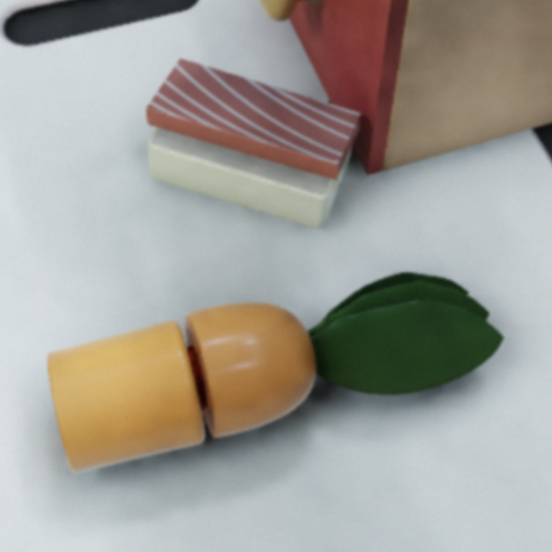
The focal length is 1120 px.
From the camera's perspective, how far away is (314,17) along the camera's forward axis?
40.9 cm

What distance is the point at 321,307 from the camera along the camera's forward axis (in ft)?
1.236

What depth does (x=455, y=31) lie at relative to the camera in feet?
1.147

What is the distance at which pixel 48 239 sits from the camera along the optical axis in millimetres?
385

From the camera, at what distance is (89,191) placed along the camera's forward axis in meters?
0.396

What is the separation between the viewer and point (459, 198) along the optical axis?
0.402 m

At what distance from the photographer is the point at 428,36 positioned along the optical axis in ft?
1.138

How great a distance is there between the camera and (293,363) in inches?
12.97

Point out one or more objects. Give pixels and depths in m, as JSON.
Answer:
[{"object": "toy sushi block", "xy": [220, 169], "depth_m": 0.380}, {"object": "orange toy carrot", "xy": [379, 336], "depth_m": 0.342}, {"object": "toy salmon sushi", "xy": [287, 132], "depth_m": 0.373}]
